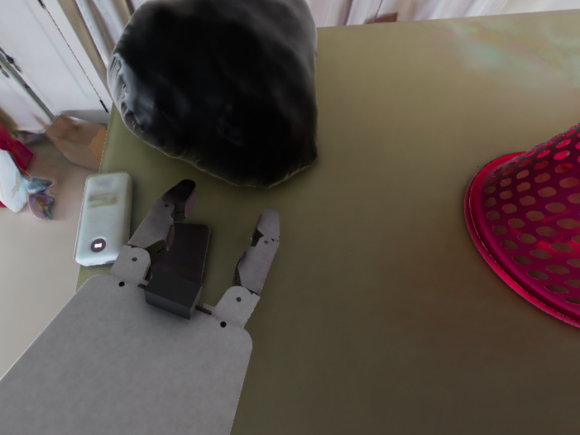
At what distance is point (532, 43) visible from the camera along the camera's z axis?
0.698 m

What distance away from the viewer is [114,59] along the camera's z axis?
0.905ft

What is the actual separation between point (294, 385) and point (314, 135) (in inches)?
13.92

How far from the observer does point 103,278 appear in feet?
0.620

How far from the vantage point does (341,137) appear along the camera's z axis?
0.494 m

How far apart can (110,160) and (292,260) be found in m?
0.361

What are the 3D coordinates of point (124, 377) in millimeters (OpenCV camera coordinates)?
(-118, 113, 151)

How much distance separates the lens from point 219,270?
0.343 meters

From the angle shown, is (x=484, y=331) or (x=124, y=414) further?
(x=484, y=331)

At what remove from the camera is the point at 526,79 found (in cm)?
63.3

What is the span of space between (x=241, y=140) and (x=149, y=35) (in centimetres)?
14.9

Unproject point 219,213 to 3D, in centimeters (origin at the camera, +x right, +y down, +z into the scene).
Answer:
(-12.0, -0.5, 38.4)

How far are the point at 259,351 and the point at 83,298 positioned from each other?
21.1cm

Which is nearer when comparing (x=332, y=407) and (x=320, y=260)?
(x=332, y=407)

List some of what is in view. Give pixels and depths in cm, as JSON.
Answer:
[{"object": "black bin bag", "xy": [178, 64], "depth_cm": 26.6}, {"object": "pink wastebasket", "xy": [502, 265], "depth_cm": 41.5}, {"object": "small carton", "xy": [74, 133], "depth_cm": 101.6}, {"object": "white power bank", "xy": [107, 204], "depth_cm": 33.1}]

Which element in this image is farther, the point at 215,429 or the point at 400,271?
the point at 400,271

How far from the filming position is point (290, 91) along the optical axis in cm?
34.2

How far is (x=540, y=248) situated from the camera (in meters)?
0.377
